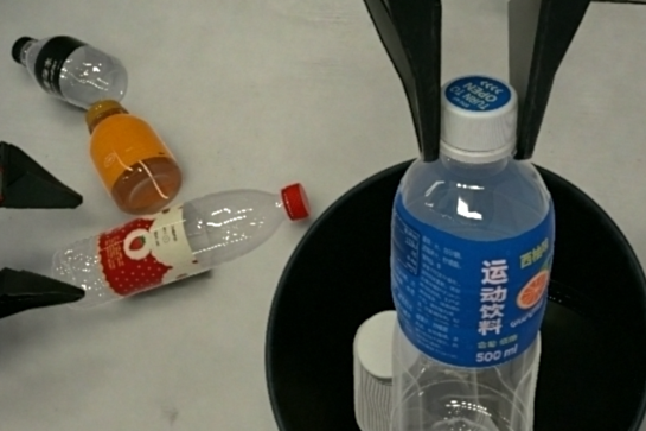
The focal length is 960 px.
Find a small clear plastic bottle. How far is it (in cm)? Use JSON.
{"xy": [85, 83], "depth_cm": 91.8}
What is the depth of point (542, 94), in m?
0.349
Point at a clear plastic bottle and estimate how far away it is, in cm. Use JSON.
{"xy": [446, 291], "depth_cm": 37.3}
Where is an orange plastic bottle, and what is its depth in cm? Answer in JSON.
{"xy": [146, 165], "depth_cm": 85.7}
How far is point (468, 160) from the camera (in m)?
0.355
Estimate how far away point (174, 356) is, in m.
0.835
